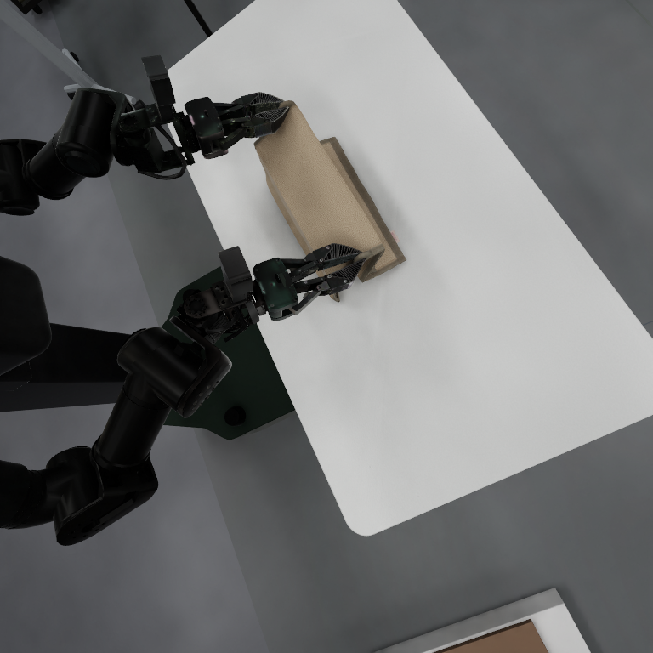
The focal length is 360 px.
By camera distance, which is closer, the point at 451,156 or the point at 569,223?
the point at 451,156

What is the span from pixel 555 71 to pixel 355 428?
1658mm

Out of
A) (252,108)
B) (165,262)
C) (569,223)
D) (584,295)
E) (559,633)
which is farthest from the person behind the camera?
(165,262)

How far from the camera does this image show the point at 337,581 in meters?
1.401

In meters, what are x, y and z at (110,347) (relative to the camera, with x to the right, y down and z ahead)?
(-0.570, 0.055, 0.964)

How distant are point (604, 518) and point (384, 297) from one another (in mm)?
1164

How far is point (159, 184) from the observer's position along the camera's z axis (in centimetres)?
193.6

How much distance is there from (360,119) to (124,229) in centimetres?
165.8

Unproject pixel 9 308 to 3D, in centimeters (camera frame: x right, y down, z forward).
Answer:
(-49.4, -2.9, 56.8)

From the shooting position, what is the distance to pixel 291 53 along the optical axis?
0.847m

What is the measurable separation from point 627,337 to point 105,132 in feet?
3.008

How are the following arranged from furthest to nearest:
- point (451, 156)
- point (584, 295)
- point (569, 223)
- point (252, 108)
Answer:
point (569, 223) > point (451, 156) > point (252, 108) > point (584, 295)

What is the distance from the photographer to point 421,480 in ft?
2.120

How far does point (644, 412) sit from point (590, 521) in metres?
0.903

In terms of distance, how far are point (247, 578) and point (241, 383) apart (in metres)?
0.866

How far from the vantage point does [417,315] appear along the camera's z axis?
0.686m

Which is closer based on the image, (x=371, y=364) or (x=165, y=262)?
(x=371, y=364)

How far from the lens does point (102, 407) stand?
1.830m

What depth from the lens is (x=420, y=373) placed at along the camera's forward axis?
67.1 centimetres

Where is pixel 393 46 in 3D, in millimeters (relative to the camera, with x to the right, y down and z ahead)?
(142, -596, 774)

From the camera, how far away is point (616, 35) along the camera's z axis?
1402mm

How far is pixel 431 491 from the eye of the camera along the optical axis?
25.16 inches

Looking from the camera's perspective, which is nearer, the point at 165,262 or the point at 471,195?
the point at 471,195
